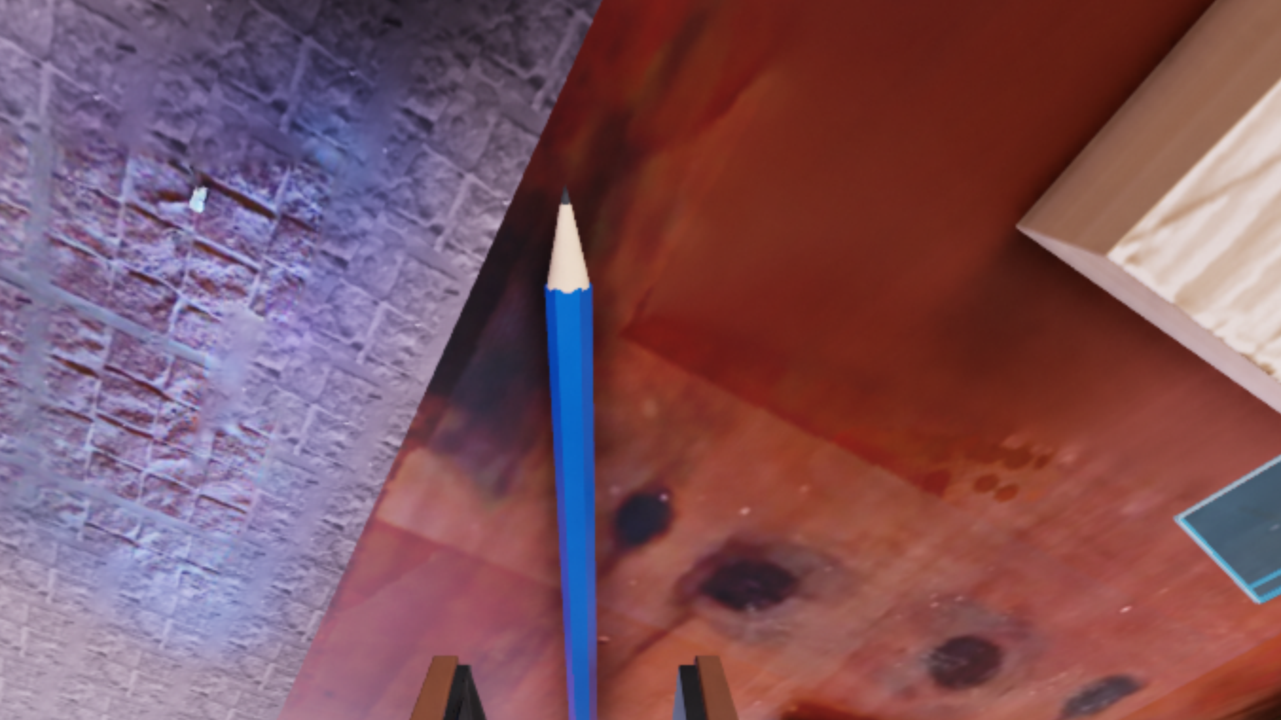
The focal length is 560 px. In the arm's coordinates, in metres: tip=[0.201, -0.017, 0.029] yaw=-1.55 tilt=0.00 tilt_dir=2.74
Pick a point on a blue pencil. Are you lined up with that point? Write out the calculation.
Blue pencil: at (575, 533)
Where the gripper would land: (580, 605)
Offset right in the picture ≈ -0.001 m
Offset up in the picture ≈ 0.022 m
Picture right, in the arm's axes = (cos(yaw), sin(yaw)) = (cos(-1.55), sin(-1.55)) = (0.021, -1.000)
Picture up, in the arm's axes = (-sin(yaw), cos(yaw)) = (1.000, 0.021)
Move = offset right · picture right + offset up · picture up = -0.001 · (0.021, -1.000) + 0.022 · (1.000, 0.021) = (0.022, 0.001) m
Goal = tip + move = (0.201, -0.017) + (0.022, 0.001) = (0.223, -0.016) m
Distance to move = √(0.022² + 0.001²) = 0.022 m
Lined up (within 0.02 m)? 0.022 ≥ 0.02, so no
